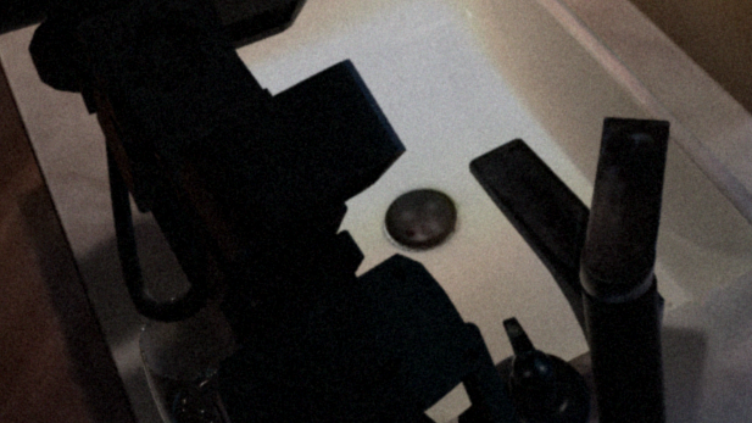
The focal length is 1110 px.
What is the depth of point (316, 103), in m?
0.266
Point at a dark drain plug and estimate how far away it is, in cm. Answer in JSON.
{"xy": [417, 220], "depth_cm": 102.0}
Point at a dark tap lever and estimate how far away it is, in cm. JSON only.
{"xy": [614, 213], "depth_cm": 63.5}
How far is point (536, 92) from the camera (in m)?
1.112
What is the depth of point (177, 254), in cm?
41.7
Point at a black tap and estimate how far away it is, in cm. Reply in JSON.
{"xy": [563, 222], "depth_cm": 68.7}
